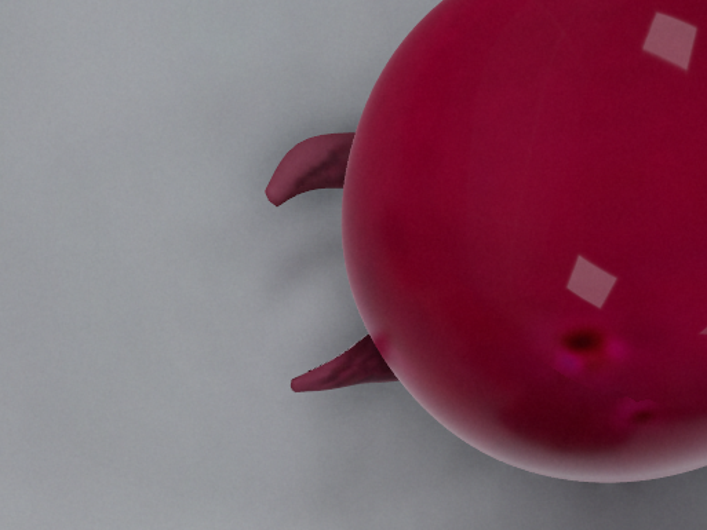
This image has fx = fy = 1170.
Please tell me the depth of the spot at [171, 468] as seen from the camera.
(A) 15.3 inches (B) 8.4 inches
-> B
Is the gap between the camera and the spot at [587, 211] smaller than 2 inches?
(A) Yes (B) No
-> B
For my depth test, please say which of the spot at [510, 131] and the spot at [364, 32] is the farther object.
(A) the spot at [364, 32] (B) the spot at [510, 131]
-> A
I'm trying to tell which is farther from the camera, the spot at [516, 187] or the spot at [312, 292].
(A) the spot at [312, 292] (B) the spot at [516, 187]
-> A
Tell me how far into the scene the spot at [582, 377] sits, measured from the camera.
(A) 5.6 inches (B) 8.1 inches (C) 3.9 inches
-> A
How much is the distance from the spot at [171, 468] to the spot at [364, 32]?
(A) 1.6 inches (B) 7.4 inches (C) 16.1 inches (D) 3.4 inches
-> D
